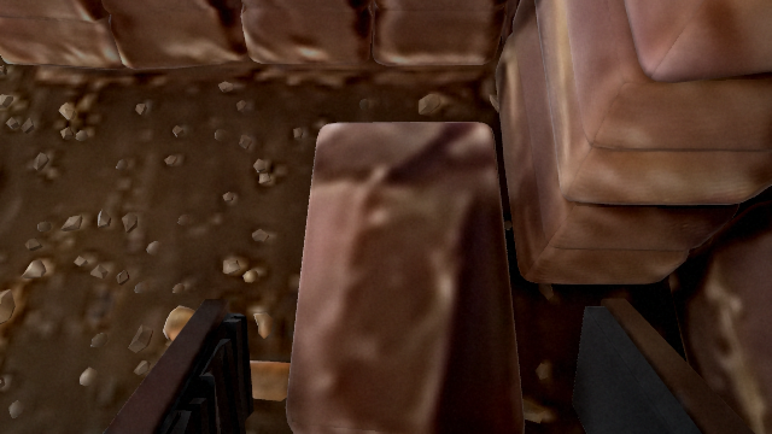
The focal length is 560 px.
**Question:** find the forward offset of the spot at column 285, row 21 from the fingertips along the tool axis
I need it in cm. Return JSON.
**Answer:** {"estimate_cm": 5.5}

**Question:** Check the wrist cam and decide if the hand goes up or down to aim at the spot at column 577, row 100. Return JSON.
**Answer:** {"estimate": "up"}

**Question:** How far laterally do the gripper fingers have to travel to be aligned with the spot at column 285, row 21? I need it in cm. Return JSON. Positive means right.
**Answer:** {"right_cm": -2.7}

